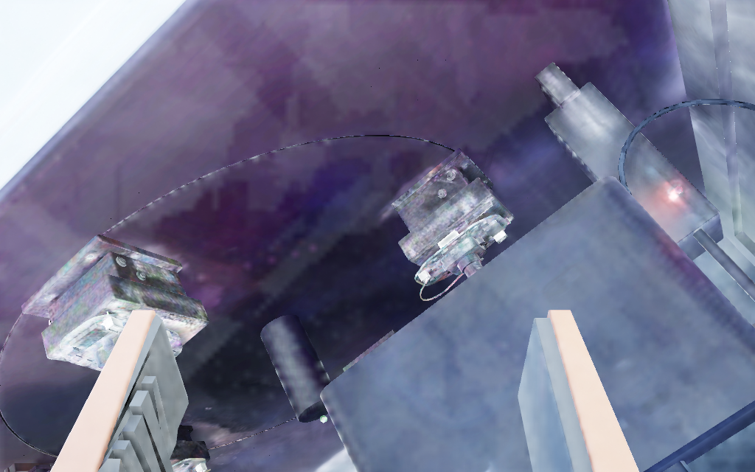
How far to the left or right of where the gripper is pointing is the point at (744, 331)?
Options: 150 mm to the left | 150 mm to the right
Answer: 150 mm to the right
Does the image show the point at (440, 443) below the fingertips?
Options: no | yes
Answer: yes
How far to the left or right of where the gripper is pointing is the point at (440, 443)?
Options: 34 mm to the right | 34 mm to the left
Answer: 34 mm to the right
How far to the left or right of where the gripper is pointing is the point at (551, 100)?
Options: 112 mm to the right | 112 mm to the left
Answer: 112 mm to the right
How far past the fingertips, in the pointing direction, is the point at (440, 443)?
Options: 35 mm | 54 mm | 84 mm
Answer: 84 mm
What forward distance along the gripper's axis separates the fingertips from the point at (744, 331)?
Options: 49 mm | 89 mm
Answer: 89 mm
